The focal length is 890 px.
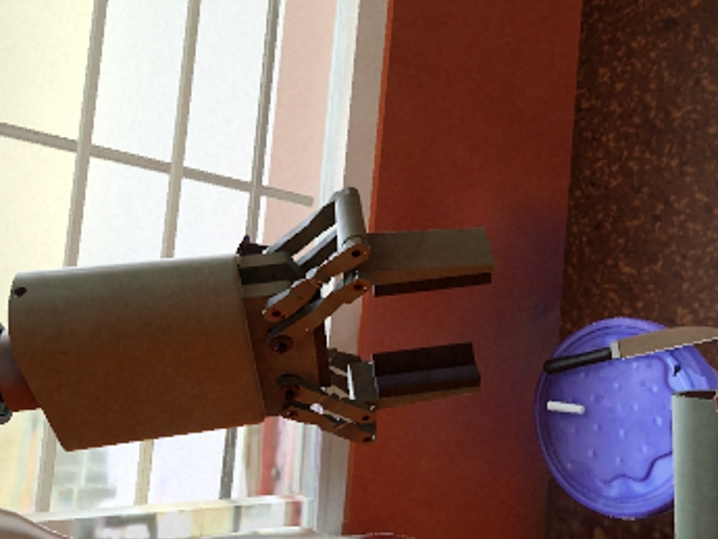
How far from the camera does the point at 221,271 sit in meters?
0.363

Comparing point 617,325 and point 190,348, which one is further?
point 617,325

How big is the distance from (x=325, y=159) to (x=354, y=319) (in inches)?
7.76

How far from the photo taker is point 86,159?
0.835 meters

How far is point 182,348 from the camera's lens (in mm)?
364

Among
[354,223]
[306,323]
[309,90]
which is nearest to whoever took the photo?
[354,223]

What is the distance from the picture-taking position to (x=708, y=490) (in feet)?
1.483

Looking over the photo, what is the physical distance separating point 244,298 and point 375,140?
2.378 ft

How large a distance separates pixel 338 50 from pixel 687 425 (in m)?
0.725

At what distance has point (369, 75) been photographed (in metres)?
1.054

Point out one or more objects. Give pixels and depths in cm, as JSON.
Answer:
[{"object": "knife", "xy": [669, 338], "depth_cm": 99.9}]

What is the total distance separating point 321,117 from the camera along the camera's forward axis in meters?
1.109

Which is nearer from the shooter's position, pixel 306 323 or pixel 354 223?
pixel 354 223

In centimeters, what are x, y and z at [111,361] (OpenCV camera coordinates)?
(-10.2, 3.8, 36.3)

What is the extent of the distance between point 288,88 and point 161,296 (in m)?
0.842

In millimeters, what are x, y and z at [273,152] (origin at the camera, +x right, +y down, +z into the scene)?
(-112, -153, 1166)

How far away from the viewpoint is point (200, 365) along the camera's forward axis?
1.226ft

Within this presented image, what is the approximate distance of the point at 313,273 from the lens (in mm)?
349
